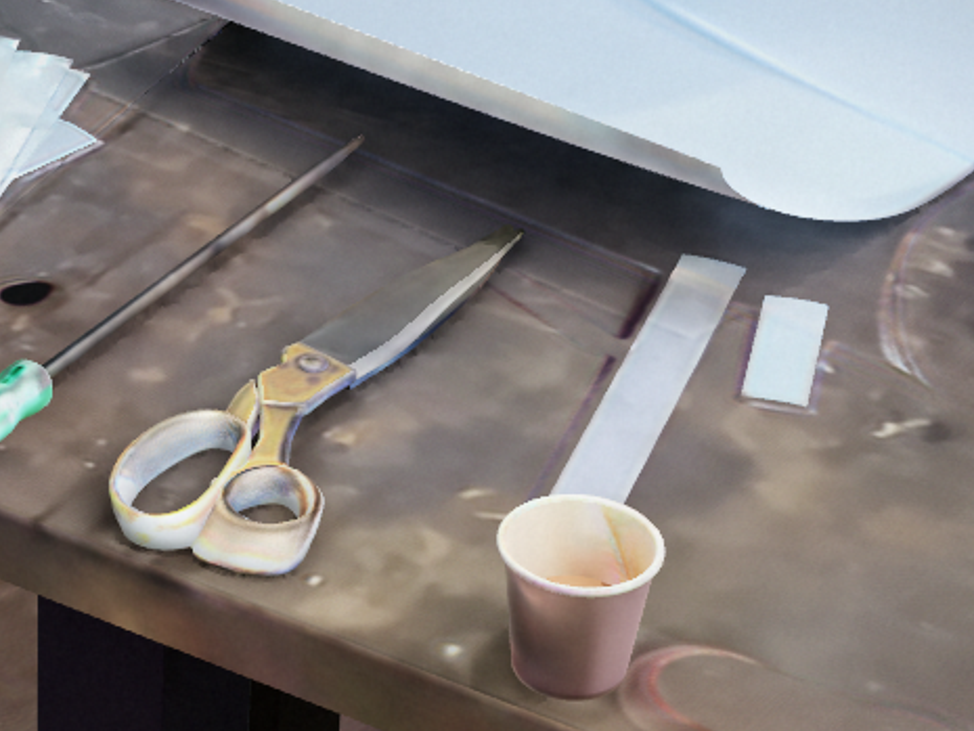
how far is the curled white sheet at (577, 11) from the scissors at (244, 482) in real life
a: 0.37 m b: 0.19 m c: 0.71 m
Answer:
a
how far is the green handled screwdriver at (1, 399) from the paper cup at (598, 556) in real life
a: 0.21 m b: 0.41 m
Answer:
a
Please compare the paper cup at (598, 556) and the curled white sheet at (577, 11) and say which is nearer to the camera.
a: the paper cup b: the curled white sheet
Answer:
a
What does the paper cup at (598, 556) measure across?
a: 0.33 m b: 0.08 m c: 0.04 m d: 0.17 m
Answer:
c
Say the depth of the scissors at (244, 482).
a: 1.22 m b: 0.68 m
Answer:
a
